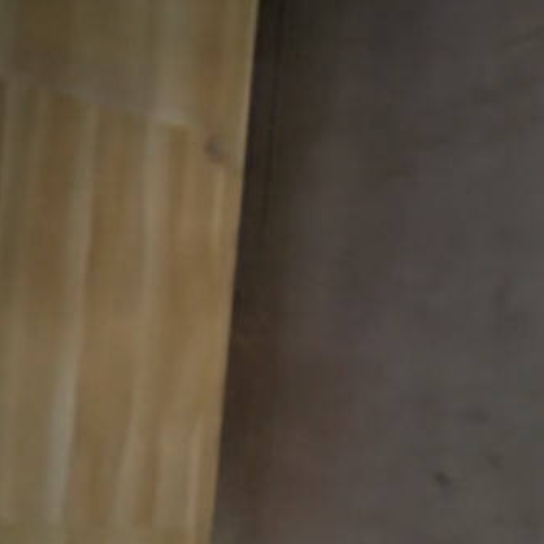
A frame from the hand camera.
What distance separates the spot at 330,275 from the camera? -> 0.559 m
In this photo, does the spot at 195,164 lie less than 0.8 m from the point the shot was taken from? -> yes
How far away does the spot at 477,249 sit from the point where this was shot? -> 0.447 m
Quick one: depth of the spot at 221,528? -> 0.655 m
Camera-to-spot at 18,139 range? -> 0.313 m
Tell me the distance from the camera to the spot at 218,23. -> 0.360 m
